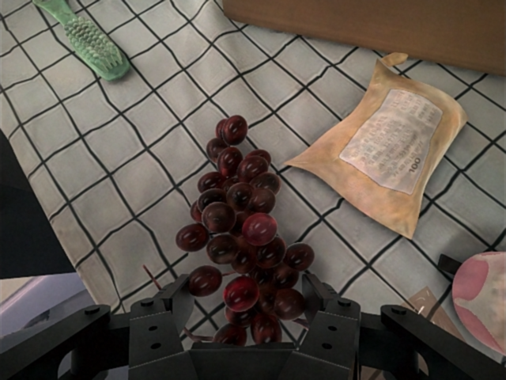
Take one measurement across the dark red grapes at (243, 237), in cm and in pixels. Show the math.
Real size ~ 13.2 cm
Endpoints: (233, 115), (253, 340)
Size in pixels = sqrt((253 - 233)**2 + (340 - 115)**2) = 226 px
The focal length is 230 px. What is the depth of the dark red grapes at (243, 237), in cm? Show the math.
Distance from the camera = focal length * real size / size in pixels = 230 * 13.2 / 226 = 13.4 cm
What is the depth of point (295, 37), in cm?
22.8
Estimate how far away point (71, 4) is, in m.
0.251
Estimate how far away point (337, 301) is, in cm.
9.4
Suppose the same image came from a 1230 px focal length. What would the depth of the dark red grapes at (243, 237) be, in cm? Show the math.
Distance from the camera = focal length * real size / size in pixels = 1230 * 13.2 / 226 = 71.8 cm
